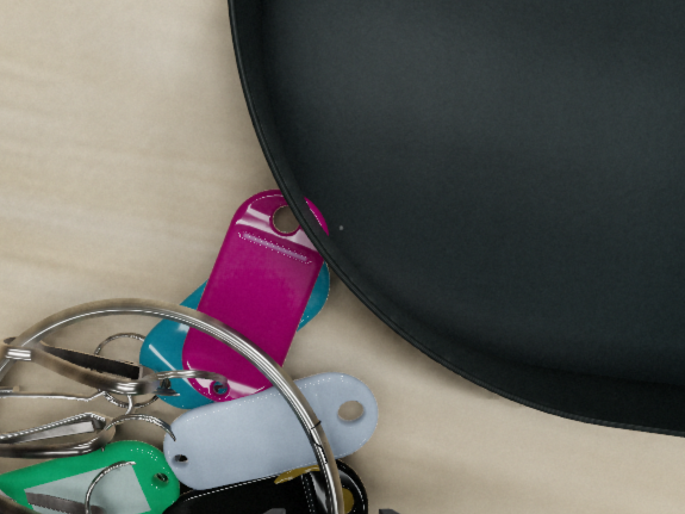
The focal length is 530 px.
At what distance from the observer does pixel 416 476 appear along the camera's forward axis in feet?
0.40

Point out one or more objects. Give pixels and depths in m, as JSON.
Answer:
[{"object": "metal key ring", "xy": [281, 440], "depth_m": 0.115}]

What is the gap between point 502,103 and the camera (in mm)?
113

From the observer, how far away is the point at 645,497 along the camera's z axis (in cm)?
12.5

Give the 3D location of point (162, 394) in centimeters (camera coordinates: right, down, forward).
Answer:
(-3.9, 3.0, 11.2)

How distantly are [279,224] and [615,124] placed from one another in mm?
74

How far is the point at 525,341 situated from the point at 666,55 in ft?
0.21

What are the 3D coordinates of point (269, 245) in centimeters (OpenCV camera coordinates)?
(-1.6, -0.2, 11.2)

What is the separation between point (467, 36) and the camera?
0.11 m

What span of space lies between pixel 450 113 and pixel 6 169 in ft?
0.31

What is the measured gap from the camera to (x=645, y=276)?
0.12 m

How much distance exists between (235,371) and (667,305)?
95 mm

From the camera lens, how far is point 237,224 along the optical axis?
0.366 ft

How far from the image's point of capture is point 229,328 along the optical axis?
10.7cm

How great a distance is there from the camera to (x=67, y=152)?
0.373 ft
